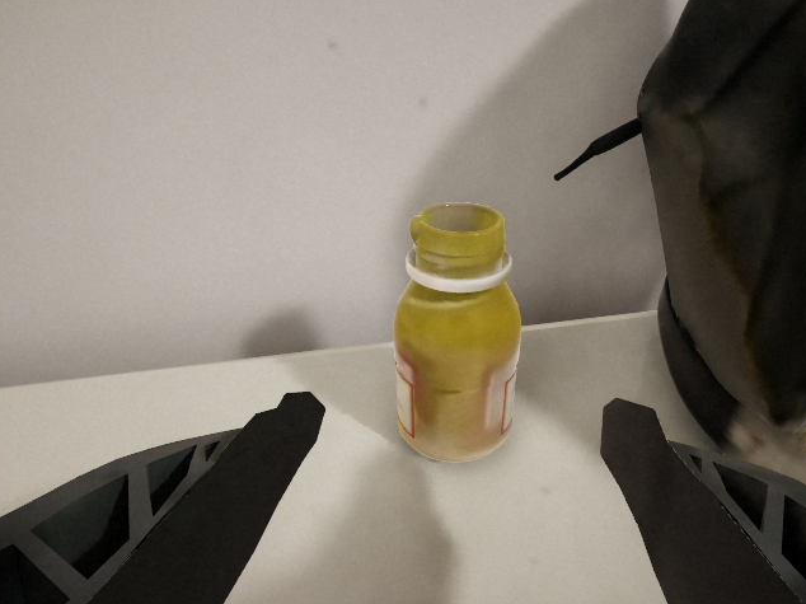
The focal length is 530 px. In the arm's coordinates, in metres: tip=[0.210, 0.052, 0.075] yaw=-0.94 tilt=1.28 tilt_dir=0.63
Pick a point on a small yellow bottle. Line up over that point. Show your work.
Small yellow bottle: at (464, 328)
Where the gripper would land: (446, 550)
Gap right in the picture ≈ 0.004 m
Gap up in the picture ≈ 0.033 m
Picture right, in the arm's axes = (cos(yaw), sin(yaw)) = (cos(-0.94), sin(-0.94)) = (0.590, -0.808)
Picture up, in the arm's axes = (-sin(yaw), cos(yaw)) = (0.808, 0.590)
Move = gap right · picture right + gap up · picture up = 0.004 · (0.590, -0.808) + 0.033 · (0.808, 0.590) = (0.029, 0.016) m
Goal = tip + move = (0.210, 0.052) + (0.029, 0.016) = (0.239, 0.068) m
Distance to move = √(0.029² + 0.016²) = 0.033 m
Lined up before the move (within 0.02 m)? 0.033 ≥ 0.02, so no
